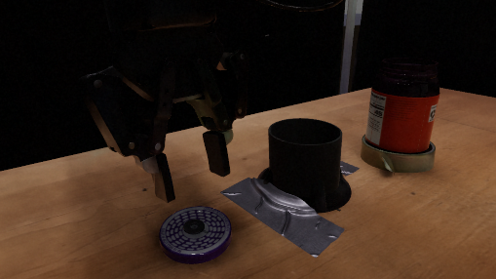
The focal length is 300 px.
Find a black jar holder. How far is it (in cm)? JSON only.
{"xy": [320, 188], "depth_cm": 29.7}
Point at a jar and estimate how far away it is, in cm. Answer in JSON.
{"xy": [398, 84], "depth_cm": 33.9}
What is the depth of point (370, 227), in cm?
27.3
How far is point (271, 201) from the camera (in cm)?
31.0
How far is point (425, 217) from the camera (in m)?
0.285
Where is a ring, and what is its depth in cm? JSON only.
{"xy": [400, 161], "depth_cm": 35.4}
